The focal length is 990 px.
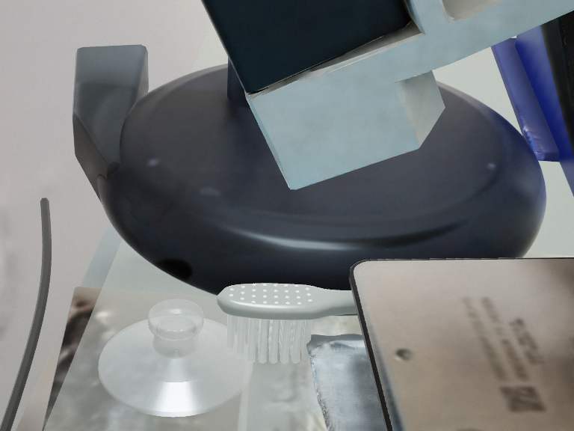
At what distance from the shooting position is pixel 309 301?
253 mm

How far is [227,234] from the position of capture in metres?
0.278

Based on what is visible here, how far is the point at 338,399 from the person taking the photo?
23.5 cm

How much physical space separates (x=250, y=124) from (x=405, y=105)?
171 millimetres

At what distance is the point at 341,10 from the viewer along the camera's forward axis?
0.155m

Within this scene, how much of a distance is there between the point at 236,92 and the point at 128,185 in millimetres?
60

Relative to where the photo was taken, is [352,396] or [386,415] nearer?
[386,415]

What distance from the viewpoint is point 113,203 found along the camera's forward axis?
0.303 metres

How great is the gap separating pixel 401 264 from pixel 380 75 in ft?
0.302

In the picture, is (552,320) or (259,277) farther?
(259,277)

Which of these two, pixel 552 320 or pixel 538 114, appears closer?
pixel 552 320

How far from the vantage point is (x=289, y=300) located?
0.828ft

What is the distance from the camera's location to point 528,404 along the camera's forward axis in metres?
0.202

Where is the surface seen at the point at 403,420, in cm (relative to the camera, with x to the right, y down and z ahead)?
(2.3, 4.0, 19.5)

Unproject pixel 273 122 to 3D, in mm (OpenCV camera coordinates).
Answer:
(-2, -15, 164)

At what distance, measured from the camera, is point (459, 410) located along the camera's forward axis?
0.652ft

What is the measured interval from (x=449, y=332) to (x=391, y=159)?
10.2cm

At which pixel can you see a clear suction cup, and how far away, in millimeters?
(144, 354), 252 millimeters
